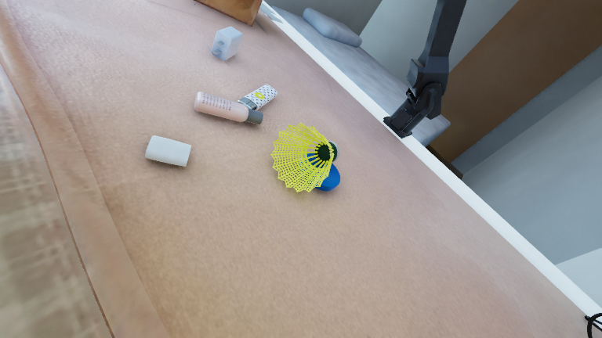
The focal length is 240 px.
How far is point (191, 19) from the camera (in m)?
0.409
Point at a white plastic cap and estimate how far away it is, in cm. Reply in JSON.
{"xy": [155, 145], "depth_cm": 18.8}
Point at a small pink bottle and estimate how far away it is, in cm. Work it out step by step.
Location: (221, 104)
Endpoints: (195, 100), (247, 115)
Span in pixels = √((247 - 195)² + (115 - 100)²) = 54 px
Real span ≈ 5.6 cm
Depth = focal length × real span / span in pixels = 240 × 5.6 / 54 = 24.9 cm
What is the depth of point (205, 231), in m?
0.176
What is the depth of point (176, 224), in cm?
17.0
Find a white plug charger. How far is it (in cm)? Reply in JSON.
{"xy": [222, 45], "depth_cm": 35.3}
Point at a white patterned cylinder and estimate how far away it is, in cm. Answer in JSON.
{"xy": [251, 98], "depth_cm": 30.9}
